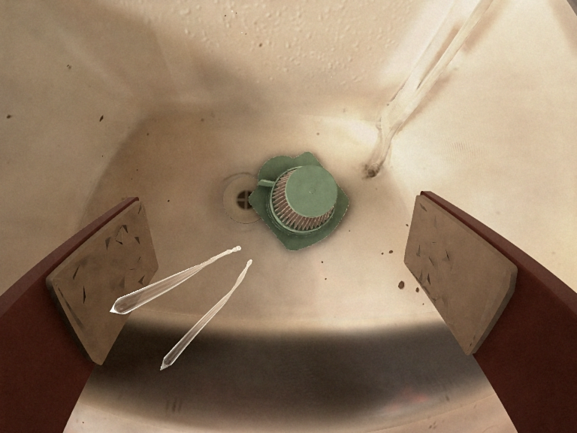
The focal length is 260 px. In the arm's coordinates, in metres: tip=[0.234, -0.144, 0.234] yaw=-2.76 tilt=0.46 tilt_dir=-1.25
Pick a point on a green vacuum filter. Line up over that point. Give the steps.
Green vacuum filter: pixel (299, 206)
Going straight down, the gripper lands at: (274, 232)
Offset right in the image ≈ 0.020 m
Offset up in the image ≈ 0.019 m
Image right, in the arm's axes = (cos(yaw), sin(yaw)) = (cos(-2.76), sin(-2.76)) = (-0.928, -0.372)
Image up, in the arm's axes = (-sin(yaw), cos(yaw)) = (0.372, -0.928)
Move = offset right × image right + offset up × image up = 0.020 × (-0.928, -0.372) + 0.019 × (0.372, -0.928) = (-0.011, -0.025) m
Target = tip + move = (0.234, -0.144) + (-0.011, -0.025) = (0.223, -0.169) m
Length of the move = √((-0.011)² + (-0.025)²) = 0.027 m
Already lined up (within 0.02 m)? 0.027 ≥ 0.02, so no
